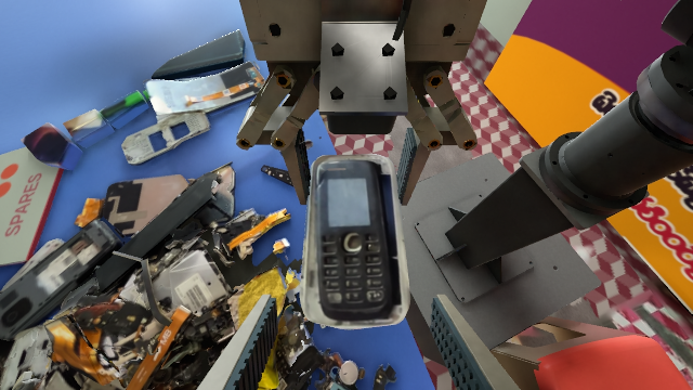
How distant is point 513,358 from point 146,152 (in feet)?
2.636

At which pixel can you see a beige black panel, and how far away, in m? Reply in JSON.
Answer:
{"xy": [127, 203], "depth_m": 0.307}

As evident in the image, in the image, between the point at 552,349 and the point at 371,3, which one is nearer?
the point at 371,3

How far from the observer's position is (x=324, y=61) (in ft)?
0.269

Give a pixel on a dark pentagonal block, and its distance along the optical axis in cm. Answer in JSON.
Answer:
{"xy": [52, 147], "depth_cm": 32.0}

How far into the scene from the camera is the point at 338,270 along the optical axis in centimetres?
16.0

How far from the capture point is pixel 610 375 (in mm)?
495

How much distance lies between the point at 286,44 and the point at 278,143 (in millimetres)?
54

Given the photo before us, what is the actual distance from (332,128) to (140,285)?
0.761 feet

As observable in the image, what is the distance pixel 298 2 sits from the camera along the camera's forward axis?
0.275ft

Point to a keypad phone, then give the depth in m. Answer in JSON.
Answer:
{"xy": [374, 273], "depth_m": 0.160}

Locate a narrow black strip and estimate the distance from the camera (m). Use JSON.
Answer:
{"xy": [273, 171], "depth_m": 0.324}

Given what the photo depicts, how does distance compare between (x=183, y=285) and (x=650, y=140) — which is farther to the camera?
(x=650, y=140)

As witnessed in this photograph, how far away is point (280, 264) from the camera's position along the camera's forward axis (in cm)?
27.1

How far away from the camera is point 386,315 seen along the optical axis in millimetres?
149

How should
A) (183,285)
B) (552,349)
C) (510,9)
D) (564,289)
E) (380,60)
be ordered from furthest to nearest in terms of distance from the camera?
1. (510,9)
2. (564,289)
3. (552,349)
4. (183,285)
5. (380,60)

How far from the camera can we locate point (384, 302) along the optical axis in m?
0.152

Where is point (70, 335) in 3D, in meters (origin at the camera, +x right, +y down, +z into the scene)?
(-0.191, 0.097, 0.178)

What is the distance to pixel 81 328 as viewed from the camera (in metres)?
0.188

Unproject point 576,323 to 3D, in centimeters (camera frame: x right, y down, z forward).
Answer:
(63.9, 35.6, 71.1)

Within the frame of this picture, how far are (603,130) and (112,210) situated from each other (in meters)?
0.611
